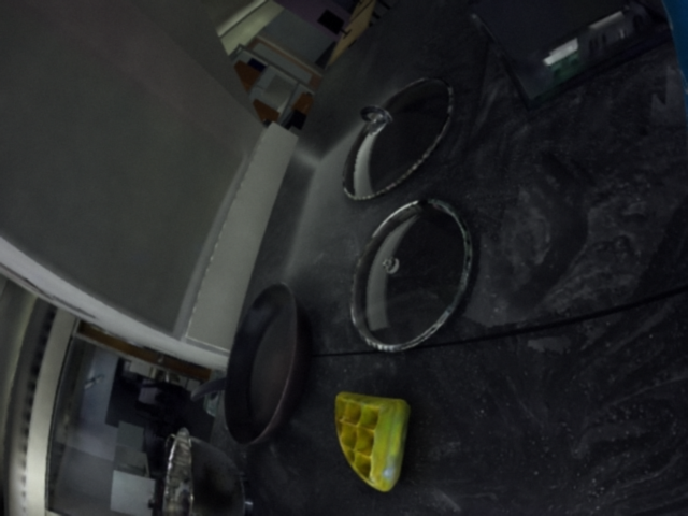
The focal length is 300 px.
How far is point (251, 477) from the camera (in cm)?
39.2
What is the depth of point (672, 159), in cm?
11.7
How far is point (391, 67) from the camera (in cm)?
61.4
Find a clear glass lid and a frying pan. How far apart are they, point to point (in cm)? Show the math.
Clear glass lid: pixel (431, 272), depth ≈ 25.8 cm
Frying pan: pixel (259, 414), depth ≈ 44.7 cm
Offset across the image ≈ 32.8 cm
Depth offset = 44.7 − 25.8 = 18.9 cm
Straight-line distance = √(offset across the image² + depth offset²) = √(32.8² + 18.9²) = 37.9 cm
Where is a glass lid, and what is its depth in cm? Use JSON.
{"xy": [423, 111], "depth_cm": 37.0}
